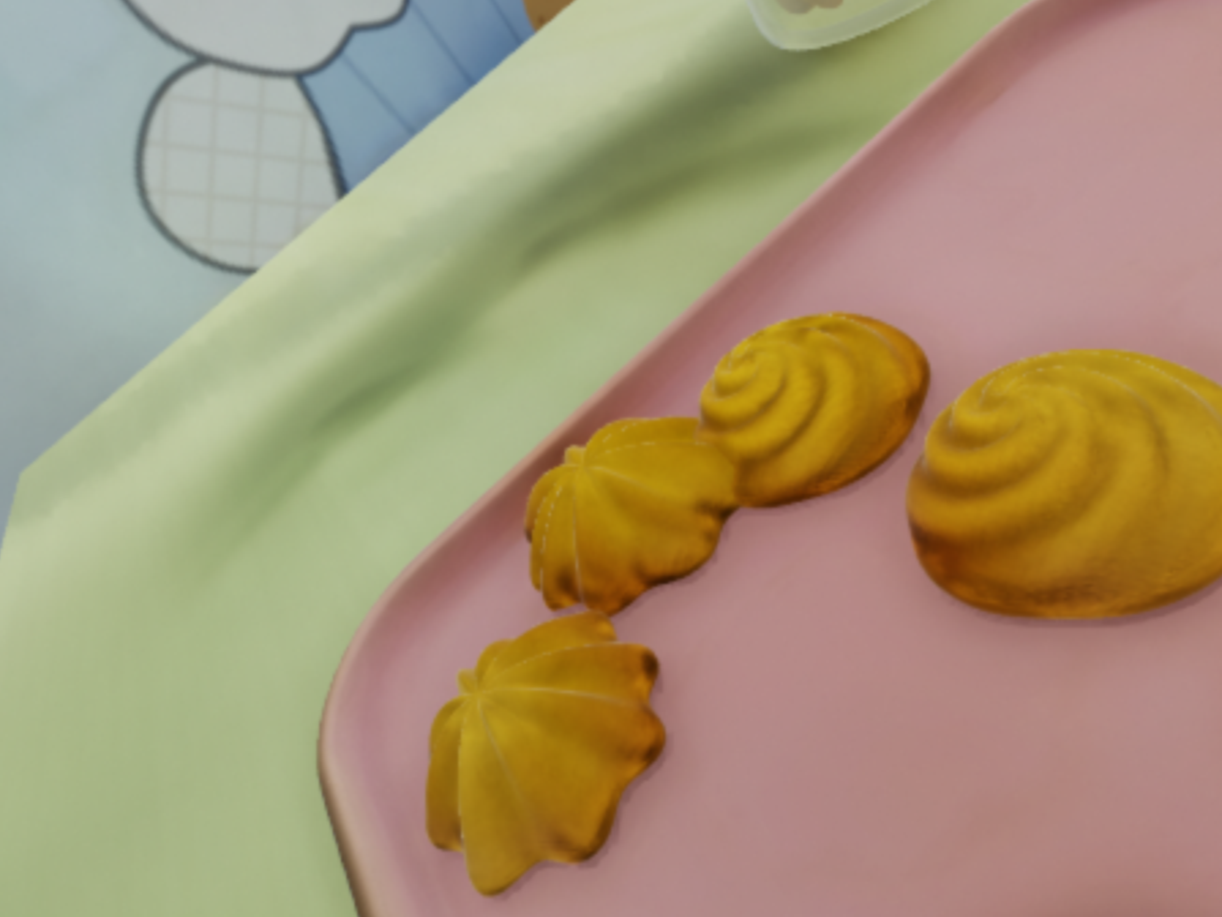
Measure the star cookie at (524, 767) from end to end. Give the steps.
Real size: about 4.2 cm
Edge pixels: (466, 863), (613, 625)
Size in pixels = sqrt((613 - 466)^2 + (863 - 625)^2) = 280 px
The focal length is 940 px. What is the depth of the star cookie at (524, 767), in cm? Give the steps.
Depth = focal length * real size / size in pixels = 940 * 4.2 / 280 = 14.1 cm
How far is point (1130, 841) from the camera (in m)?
0.092
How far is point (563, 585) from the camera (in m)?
0.164
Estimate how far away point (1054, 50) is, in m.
0.205
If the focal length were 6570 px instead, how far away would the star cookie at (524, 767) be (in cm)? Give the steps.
Depth = focal length * real size / size in pixels = 6570 * 4.2 / 280 = 98.5 cm
